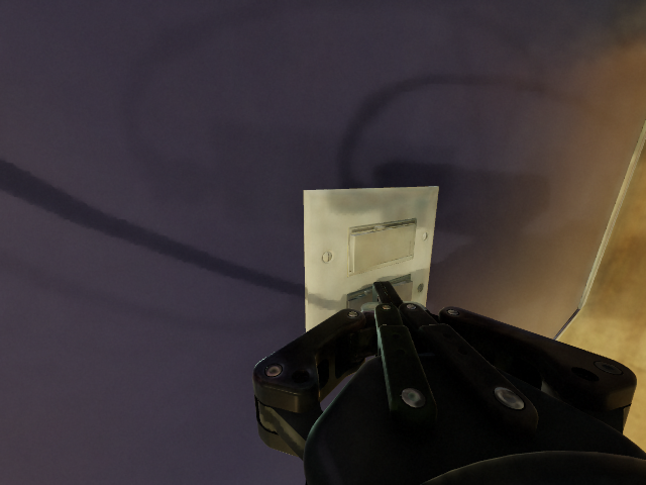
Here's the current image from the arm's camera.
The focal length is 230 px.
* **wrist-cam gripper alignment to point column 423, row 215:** Right by 3.8 cm, then up by 5.3 cm
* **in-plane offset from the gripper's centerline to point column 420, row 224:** Right by 3.6 cm, then up by 4.6 cm
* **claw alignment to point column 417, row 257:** Right by 3.6 cm, then up by 1.9 cm
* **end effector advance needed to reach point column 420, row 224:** 3.1 cm
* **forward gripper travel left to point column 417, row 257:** 3.2 cm
